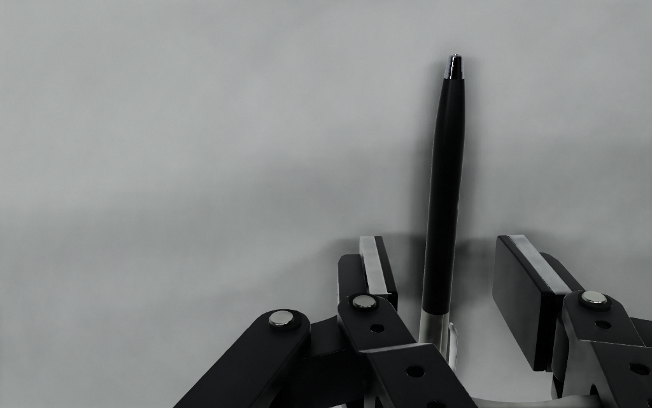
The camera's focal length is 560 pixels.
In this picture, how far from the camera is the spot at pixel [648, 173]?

about 16.5 centimeters

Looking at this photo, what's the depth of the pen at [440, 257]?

about 16.3 centimeters

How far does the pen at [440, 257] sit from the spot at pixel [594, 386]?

about 6.9 centimeters

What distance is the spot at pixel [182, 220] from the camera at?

about 17.0 centimeters

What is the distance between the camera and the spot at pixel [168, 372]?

about 18.9 centimeters

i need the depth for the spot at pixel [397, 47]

about 15.2 centimeters

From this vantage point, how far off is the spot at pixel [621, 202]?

about 16.8 centimeters

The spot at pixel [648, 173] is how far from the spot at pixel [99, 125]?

about 16.1 centimeters

